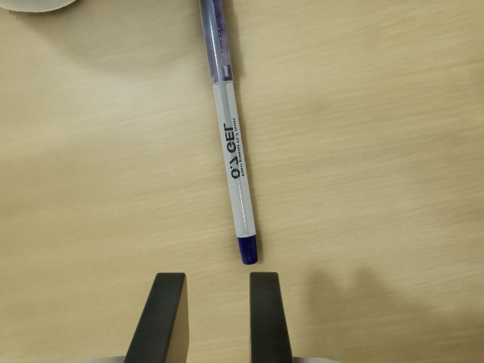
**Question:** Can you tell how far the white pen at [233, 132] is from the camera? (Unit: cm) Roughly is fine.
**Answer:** 19 centimetres

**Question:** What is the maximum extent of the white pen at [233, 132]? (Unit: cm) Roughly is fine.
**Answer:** 9 centimetres

